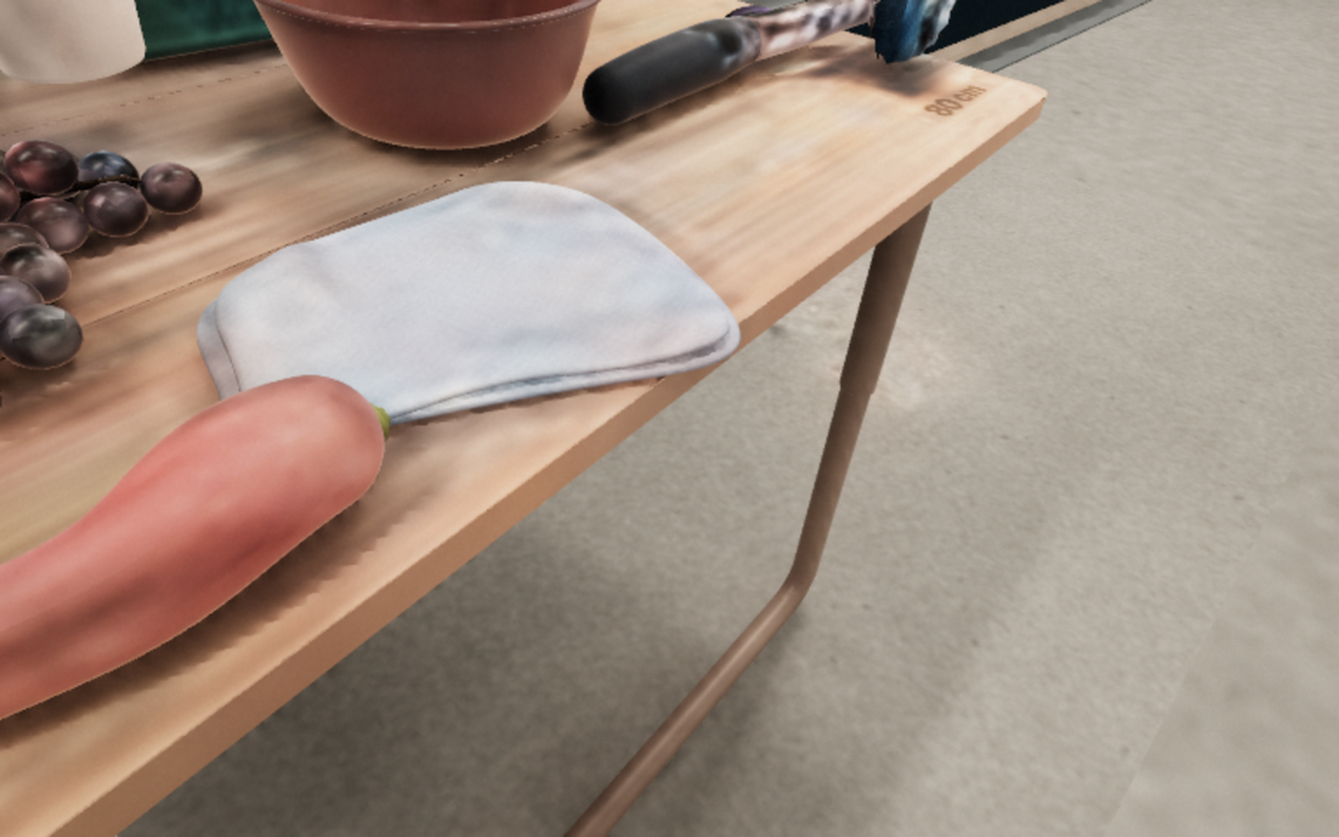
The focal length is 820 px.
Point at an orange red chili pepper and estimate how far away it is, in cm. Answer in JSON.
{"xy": [244, 468], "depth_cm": 16.8}
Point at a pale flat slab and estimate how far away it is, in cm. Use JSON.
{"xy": [475, 281], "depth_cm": 26.6}
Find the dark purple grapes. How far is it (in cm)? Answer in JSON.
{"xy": [169, 189], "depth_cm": 28.6}
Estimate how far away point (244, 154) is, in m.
0.338
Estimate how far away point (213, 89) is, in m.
0.384
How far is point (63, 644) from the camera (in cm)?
15.0
